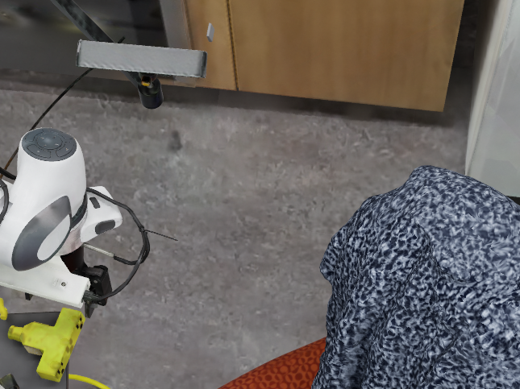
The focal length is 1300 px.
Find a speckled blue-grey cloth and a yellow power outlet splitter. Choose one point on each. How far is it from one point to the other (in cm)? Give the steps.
Speckled blue-grey cloth: pixel (418, 385), depth ≈ 173.7 cm
Yellow power outlet splitter: pixel (57, 352), depth ≈ 191.2 cm
Difference in the image plane ≈ 50.9 cm
Depth difference = 191.2 − 173.7 = 17.5 cm
Straight-line distance = √(difference in the image plane² + depth difference²) = √(50.9² + 17.5²) = 53.8 cm
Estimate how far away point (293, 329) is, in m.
2.745
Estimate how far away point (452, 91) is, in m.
2.956
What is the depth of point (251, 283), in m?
2.792
